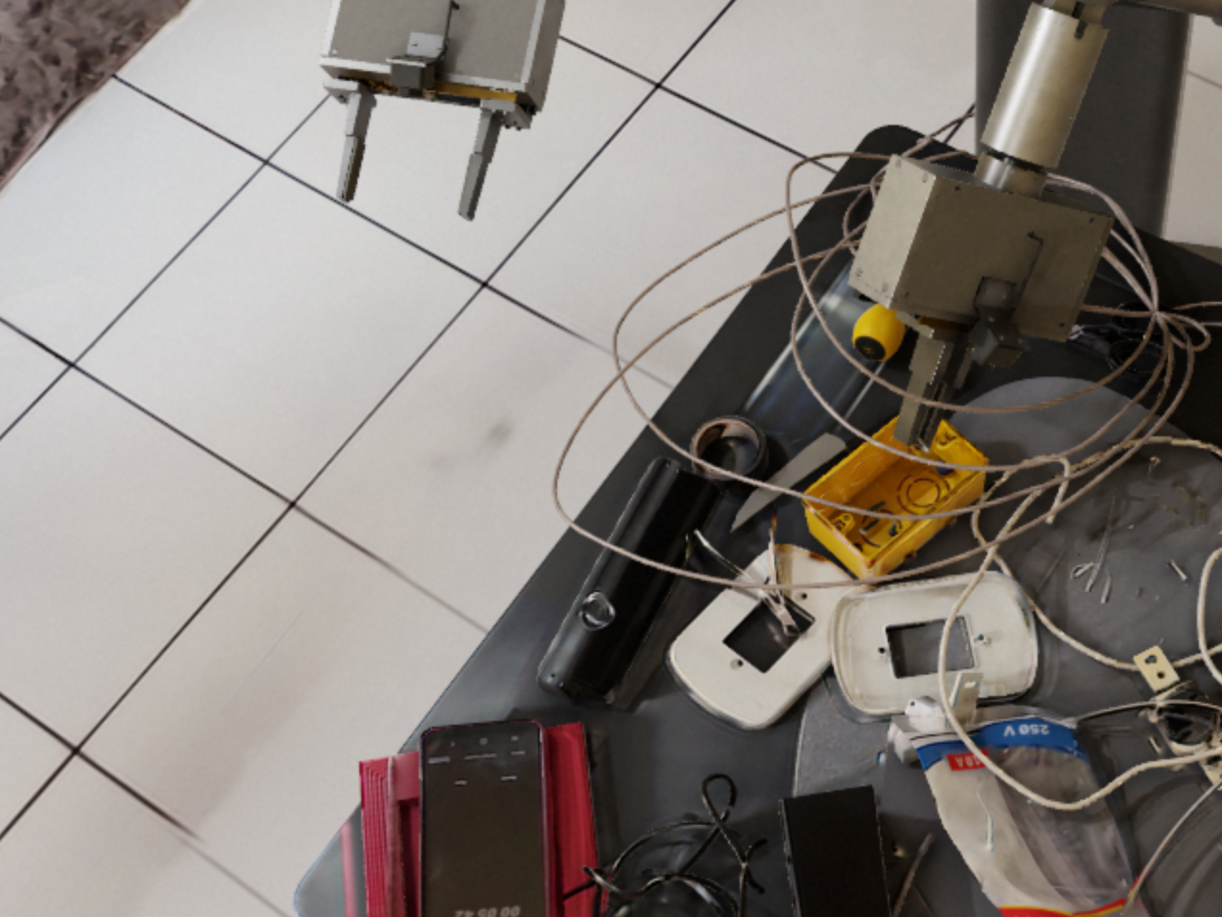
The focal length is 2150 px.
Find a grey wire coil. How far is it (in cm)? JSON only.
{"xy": [1169, 341], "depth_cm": 140.1}
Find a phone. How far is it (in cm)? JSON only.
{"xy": [502, 800], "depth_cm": 126.7}
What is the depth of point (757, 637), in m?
1.34
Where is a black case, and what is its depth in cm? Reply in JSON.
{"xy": [621, 614], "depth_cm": 133.4}
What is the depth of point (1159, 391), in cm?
141.3
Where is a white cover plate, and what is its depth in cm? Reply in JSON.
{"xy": [763, 698], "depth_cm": 131.3}
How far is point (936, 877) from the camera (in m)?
1.25
